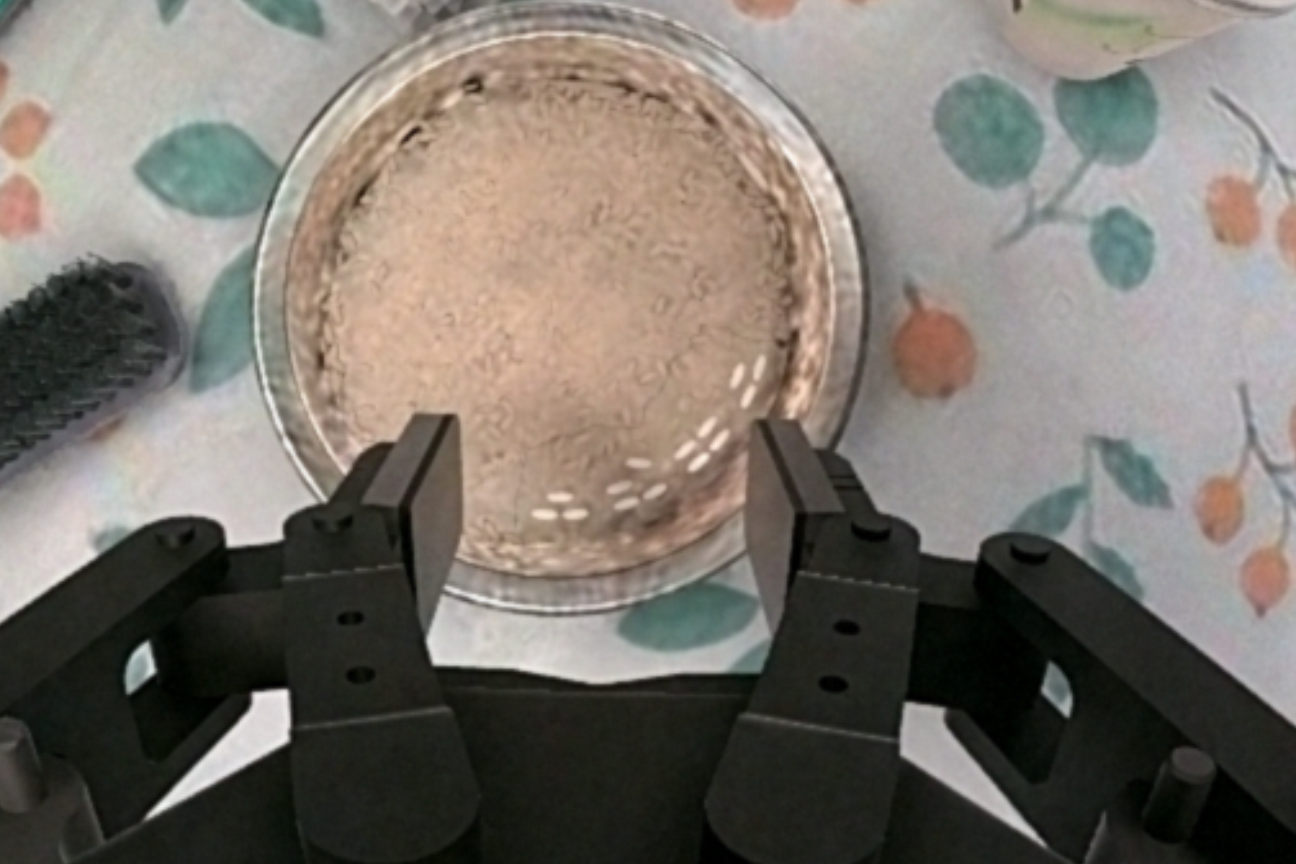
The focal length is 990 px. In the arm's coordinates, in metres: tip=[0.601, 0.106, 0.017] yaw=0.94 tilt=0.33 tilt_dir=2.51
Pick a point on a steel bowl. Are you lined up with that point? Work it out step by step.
Steel bowl: at (381, 119)
Where the gripper would land: (605, 457)
Gap right in the image ~ -0.051 m
Gap up in the image ~ 0.074 m
Image right, in the arm's axes = (cos(yaw), sin(yaw)) = (cos(0.94), sin(0.94)) = (0.590, 0.808)
Image up, in the arm's axes = (-sin(yaw), cos(yaw)) = (-0.808, 0.590)
Move = gap right * image right + gap up * image up = -0.051 * (0.590, 0.808) + 0.074 * (-0.808, 0.590) = (-0.090, 0.002) m
Goal = tip + move = (0.601, 0.106) + (-0.090, 0.002) = (0.511, 0.108) m
Distance to move = sqrt((-0.090)**2 + 0.002**2) = 0.090 m
Lined up (within 0.02 m)? 0.090 >= 0.02, so no
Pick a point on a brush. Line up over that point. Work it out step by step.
Brush: at (75, 340)
Where the gripper would land: (605, 457)
Gap right in the image ~ -0.128 m
Gap up in the image ~ 0.024 m
Image right, in the arm's axes = (cos(yaw), sin(yaw)) = (cos(0.94), sin(0.94)) = (0.590, 0.808)
Image up, in the arm's axes = (-sin(yaw), cos(yaw)) = (-0.808, 0.590)
Move = gap right * image right + gap up * image up = -0.128 * (0.590, 0.808) + 0.024 * (-0.808, 0.590) = (-0.095, -0.089) m
Goal = tip + move = (0.601, 0.106) + (-0.095, -0.089) = (0.506, 0.017) m
Distance to move = sqrt((-0.095)**2 + (-0.089)**2) = 0.130 m
Already lined up (within 0.02 m)? 0.130 >= 0.02, so no
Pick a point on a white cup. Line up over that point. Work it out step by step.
White cup: at (1089, 21)
Where the gripper would land: (605, 457)
Gap right in the image ~ 0.113 m
Gap up in the image ~ 0.103 m
Image right, in the arm's axes = (cos(yaw), sin(yaw)) = (cos(0.94), sin(0.94)) = (0.590, 0.808)
Image up, in the arm's axes = (-sin(yaw), cos(yaw)) = (-0.808, 0.590)
Move = gap right * image right + gap up * image up = 0.113 * (0.590, 0.808) + 0.103 * (-0.808, 0.590) = (-0.017, 0.152) m
Goal = tip + move = (0.601, 0.106) + (-0.017, 0.152) = (0.584, 0.258) m
Distance to move = sqrt((-0.017)**2 + 0.152**2) = 0.153 m
Already lined up (within 0.02 m)? 0.153 >= 0.02, so no
